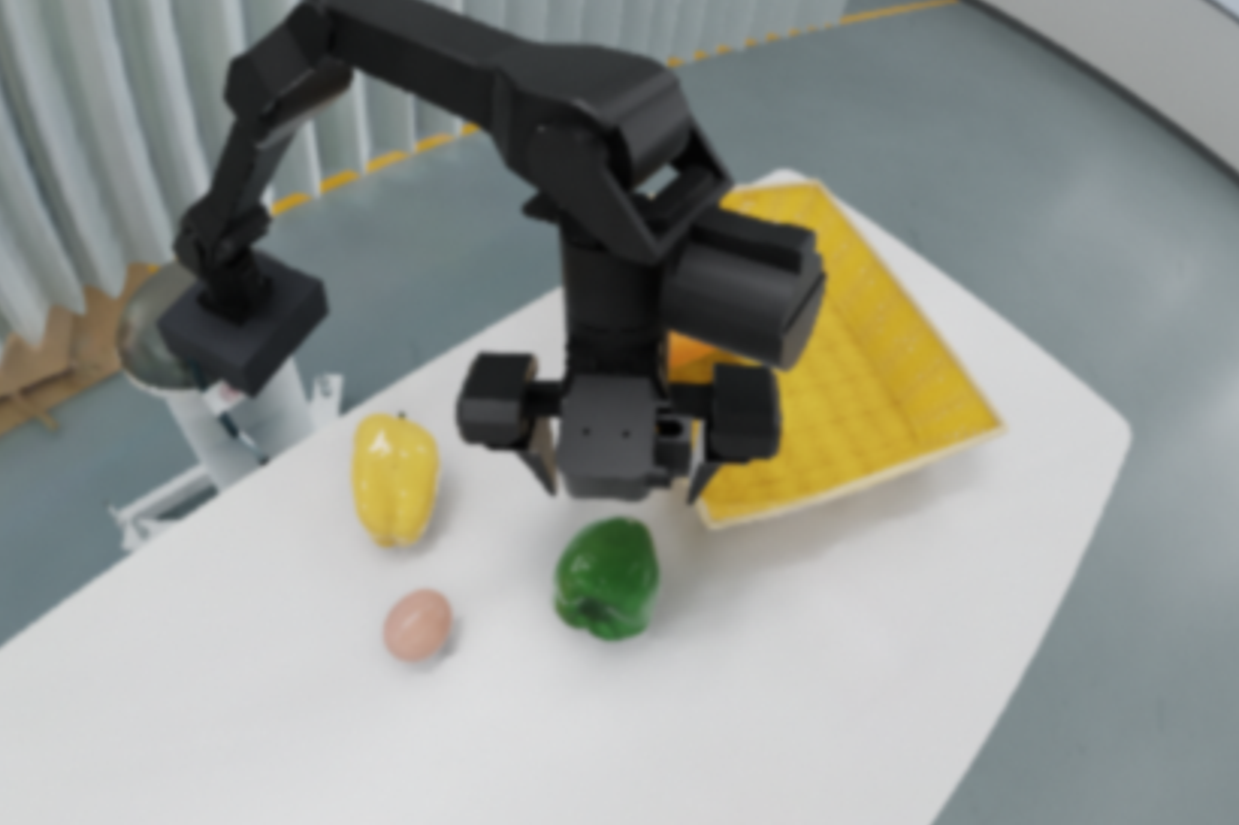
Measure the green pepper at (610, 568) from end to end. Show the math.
Physical size: about 9.2 cm
Edges: (589, 634), (628, 517)
Size in pixels = sqrt((628 - 589)^2 + (634 - 517)^2) = 123 px
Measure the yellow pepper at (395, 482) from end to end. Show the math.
Physical size: about 9.7 cm
Edges: (395, 417), (395, 543)
Size in pixels = 543 - 417 = 126 px
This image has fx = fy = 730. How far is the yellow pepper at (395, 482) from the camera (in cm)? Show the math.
Distance from the camera = focal length * physical size / size in pixels = 730 * 9.7 / 126 = 56.2 cm
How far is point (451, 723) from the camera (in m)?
0.47
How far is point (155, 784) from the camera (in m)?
0.39
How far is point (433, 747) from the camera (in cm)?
45.8
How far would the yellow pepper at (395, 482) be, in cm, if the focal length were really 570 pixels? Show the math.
Distance from the camera = focal length * physical size / size in pixels = 570 * 9.7 / 126 = 43.9 cm
